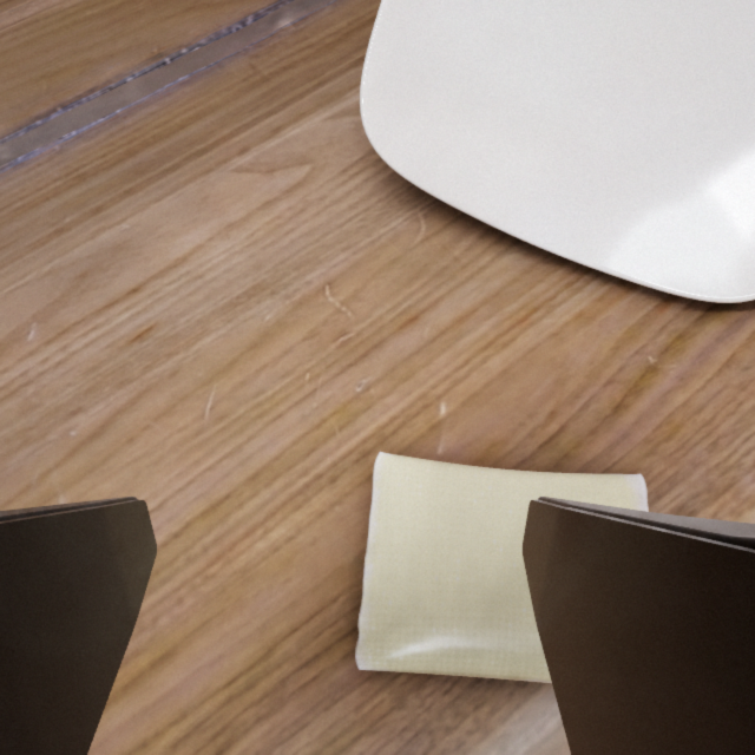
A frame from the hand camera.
(1) how far ahead along the gripper direction is point column 210, row 313
Give it in inches.
Solution: 8.3
(2) how far ahead along the gripper direction is point column 746, row 184
Give it in inches.
Solution: 8.9
(3) how far ahead along the gripper direction is point column 105, row 422
Give it in inches.
Solution: 6.4
(4) Is my end effector aligned on point column 210, row 313 inside 2 in?
Solution: nope
